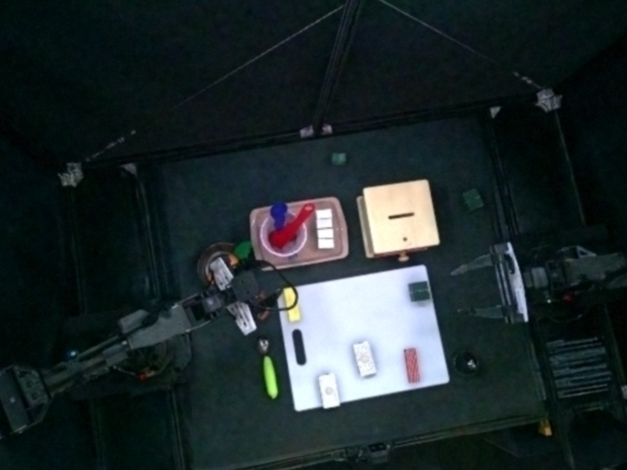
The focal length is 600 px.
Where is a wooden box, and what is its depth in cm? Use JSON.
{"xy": [394, 230], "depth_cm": 132.9}
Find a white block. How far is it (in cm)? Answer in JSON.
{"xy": [328, 378], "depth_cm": 134.3}
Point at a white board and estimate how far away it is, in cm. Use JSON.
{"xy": [405, 320], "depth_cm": 139.7}
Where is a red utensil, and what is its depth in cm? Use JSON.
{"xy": [286, 237], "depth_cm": 136.4}
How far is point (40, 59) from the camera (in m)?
0.89
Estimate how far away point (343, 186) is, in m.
1.46
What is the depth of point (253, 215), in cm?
142.0
